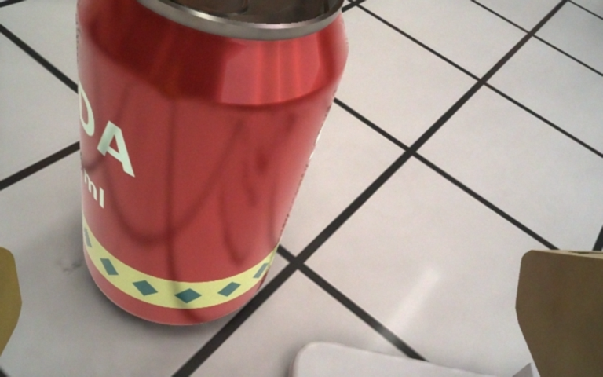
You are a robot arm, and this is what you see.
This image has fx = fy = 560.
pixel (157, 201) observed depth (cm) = 13.7
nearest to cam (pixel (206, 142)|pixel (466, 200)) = pixel (206, 142)
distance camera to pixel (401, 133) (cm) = 29.3
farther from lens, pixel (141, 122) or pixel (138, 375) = pixel (138, 375)
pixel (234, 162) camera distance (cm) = 12.8
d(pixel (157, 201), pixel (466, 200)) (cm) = 17.7
